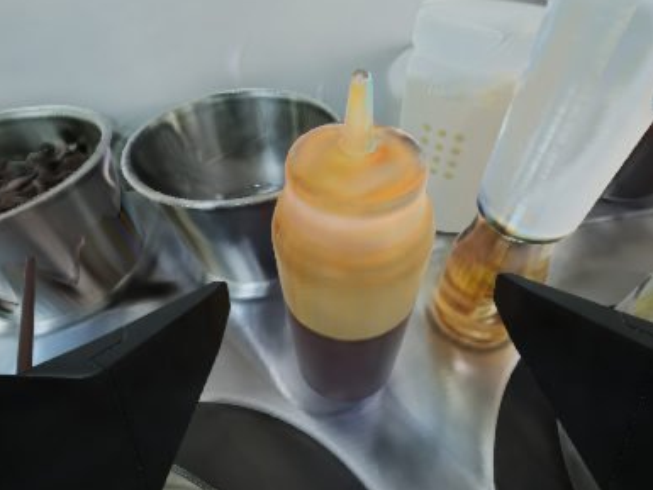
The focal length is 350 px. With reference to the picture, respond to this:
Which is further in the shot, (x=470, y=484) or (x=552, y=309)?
(x=470, y=484)

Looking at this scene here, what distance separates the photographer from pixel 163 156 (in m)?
0.281

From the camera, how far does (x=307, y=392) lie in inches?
9.12

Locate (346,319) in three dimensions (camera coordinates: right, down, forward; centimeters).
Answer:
(0.8, 3.0, 14.1)

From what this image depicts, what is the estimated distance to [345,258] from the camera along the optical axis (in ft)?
0.390

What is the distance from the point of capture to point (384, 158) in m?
0.115

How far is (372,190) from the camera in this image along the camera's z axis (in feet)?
0.353

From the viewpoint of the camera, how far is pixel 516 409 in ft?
0.717

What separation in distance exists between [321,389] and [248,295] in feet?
0.331

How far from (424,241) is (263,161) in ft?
0.825

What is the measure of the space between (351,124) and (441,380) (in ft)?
0.628

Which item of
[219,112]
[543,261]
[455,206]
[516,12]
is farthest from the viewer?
[219,112]

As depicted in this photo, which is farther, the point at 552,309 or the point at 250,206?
the point at 250,206

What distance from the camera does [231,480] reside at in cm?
20.1

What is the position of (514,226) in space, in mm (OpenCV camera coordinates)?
(91, -9, 166)

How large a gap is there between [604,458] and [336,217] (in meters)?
0.086

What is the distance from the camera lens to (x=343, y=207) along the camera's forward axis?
10.7 centimetres

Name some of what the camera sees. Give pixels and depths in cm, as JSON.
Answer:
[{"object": "white topped oil sprayer", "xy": [524, 211], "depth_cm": 15.7}, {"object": "squeeze bottle", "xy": [328, 314], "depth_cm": 14.1}, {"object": "long chopstick", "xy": [22, 361], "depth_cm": 15.3}]
